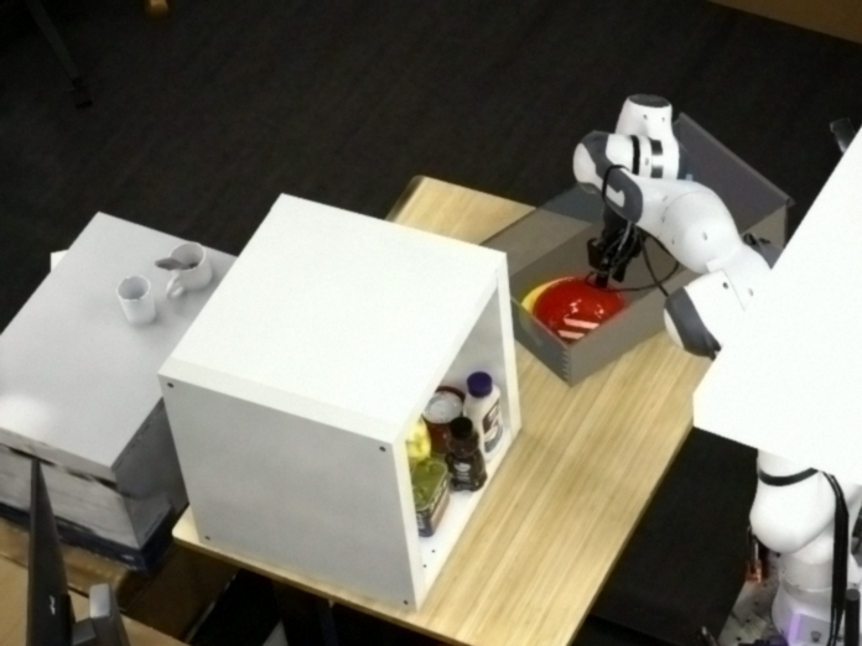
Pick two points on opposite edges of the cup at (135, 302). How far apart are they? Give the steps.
Physical size ≈ 9.0 cm
Opposite edges: (131, 276), (139, 325)
Apparent size = √((139 - 131)² + (325 - 276)²) = 50 px
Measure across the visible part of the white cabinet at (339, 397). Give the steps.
Physical size ≈ 57.9 cm
Opposite edges: (284, 570), (396, 224)
Apparent size = √((396 - 284)² + (570 - 224)²) = 364 px
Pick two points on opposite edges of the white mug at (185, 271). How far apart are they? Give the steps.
Physical size ≈ 8.6 cm
Opposite edges: (176, 246), (192, 291)
Apparent size = √((192 - 176)² + (291 - 246)²) = 48 px
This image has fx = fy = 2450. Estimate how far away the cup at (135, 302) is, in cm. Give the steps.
Distance = focal length · physical size / apparent size = 2450 · 9.0 / 50 = 441.0 cm
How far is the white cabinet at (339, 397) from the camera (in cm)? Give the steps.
Distance = focal length · physical size / apparent size = 2450 · 57.9 / 364 = 389.7 cm
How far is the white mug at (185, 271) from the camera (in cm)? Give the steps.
Distance = focal length · physical size / apparent size = 2450 · 8.6 / 48 = 439.0 cm
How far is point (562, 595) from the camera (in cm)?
384.4
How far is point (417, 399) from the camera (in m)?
3.591
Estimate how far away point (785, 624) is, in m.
3.974
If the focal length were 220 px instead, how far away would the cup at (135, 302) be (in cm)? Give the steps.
Distance = focal length · physical size / apparent size = 220 · 9.0 / 50 = 39.6 cm
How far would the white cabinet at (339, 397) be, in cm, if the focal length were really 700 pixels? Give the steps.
Distance = focal length · physical size / apparent size = 700 · 57.9 / 364 = 111.3 cm
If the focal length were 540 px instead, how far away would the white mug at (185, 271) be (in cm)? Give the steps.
Distance = focal length · physical size / apparent size = 540 · 8.6 / 48 = 96.8 cm
